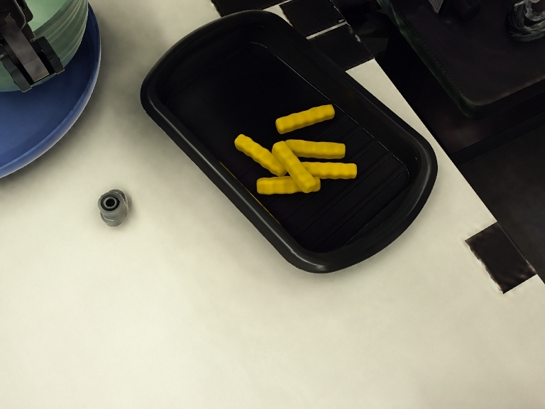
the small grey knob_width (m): 0.024
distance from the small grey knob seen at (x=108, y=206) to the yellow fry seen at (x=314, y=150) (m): 0.174
